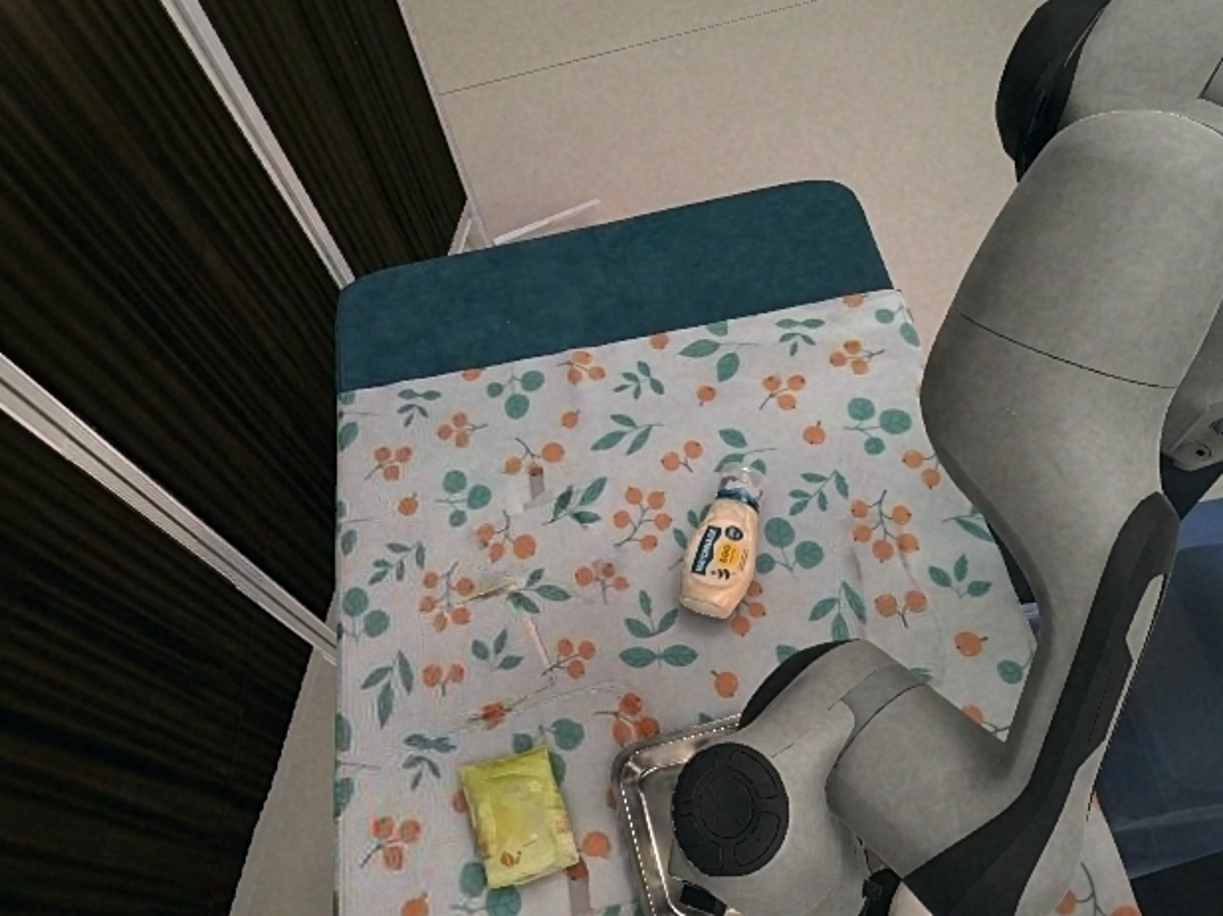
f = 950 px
Quick question, how long is the mayonnaise bottle seen at <724, 573>? Report lengths in centimetres. Format: JSON
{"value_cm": 13.4}
So how far away from us is the mayonnaise bottle seen at <724, 573> in this picture? Report lengths in centimetres. Format: JSON
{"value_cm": 96.7}
Is the green packet small enough across to fit a 20 cm opening? Format: JSON
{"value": true}
Tell me how far into the scene the green packet sits, measured from the camera. Report lengths in centimetres. Format: JSON
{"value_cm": 91.3}
